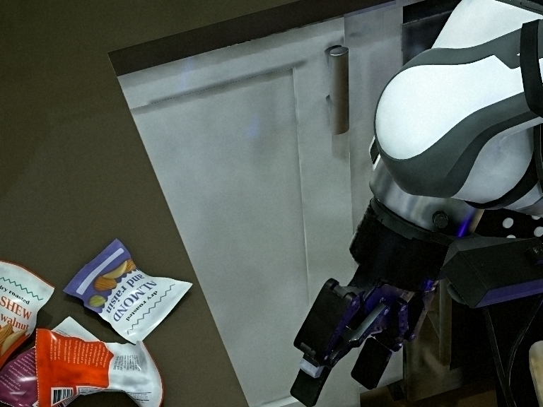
Where along the depth axis is point (x=464, y=342), counting from the camera?
A) 2.74m B) 0.48m C) 0.86m D) 1.53m
A

Report the depth value at the purple white sachet located at (x=122, y=306).
A) 5.54m B) 1.82m C) 3.18m D) 9.64m
B

Where along the depth axis is point (x=199, y=15), counting from the camera?
A) 4.33m B) 1.01m C) 2.09m
C

distance from point (x=464, y=342) to point (x=13, y=264)?
A) 1.54m B) 1.05m
B

Please tell me the depth of point (x=85, y=335) as seen from the camera.
A) 1.83m B) 3.75m
A

At what distance from the camera does point (x=321, y=393) appear?
A) 1.58m B) 0.94m C) 2.67m
C

Who's farther from the camera here, point (x=94, y=148) or point (x=489, y=1)?
A) point (x=489, y=1) B) point (x=94, y=148)
B

The purple white sachet located at (x=122, y=306) from point (x=489, y=1), distance?
A) 0.53m B) 0.07m C) 0.27m D) 0.14m
A

